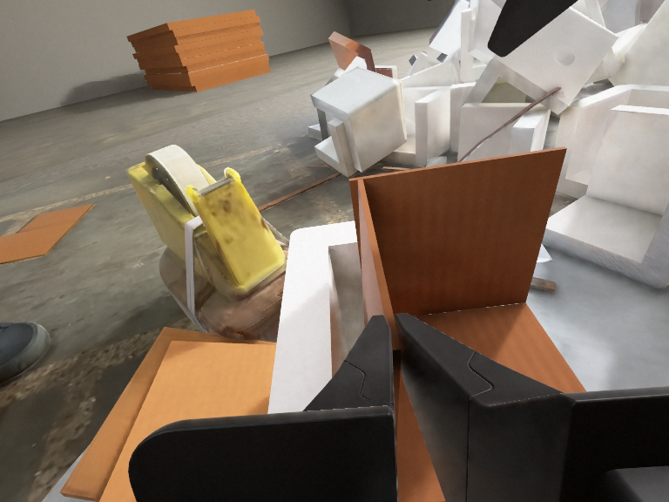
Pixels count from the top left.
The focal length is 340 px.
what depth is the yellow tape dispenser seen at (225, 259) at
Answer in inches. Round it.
about 14 inches
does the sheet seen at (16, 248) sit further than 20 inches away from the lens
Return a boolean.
true
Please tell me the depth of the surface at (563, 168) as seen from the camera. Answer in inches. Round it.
about 24 inches
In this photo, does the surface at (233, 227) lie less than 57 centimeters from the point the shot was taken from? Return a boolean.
true
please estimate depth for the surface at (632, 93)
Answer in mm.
about 588 millimeters
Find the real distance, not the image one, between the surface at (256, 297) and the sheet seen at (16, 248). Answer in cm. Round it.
about 82 centimeters
